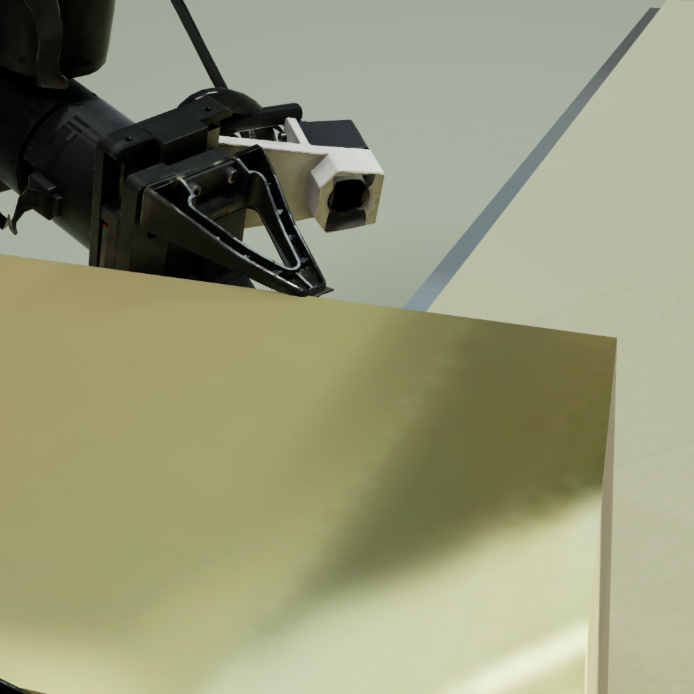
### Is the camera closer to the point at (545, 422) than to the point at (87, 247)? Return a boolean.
true

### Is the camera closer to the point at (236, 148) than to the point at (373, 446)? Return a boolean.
false

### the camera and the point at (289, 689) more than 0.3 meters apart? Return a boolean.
true

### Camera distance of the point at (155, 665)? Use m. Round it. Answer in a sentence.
The point at (155, 665) sits about 0.50 meters away.

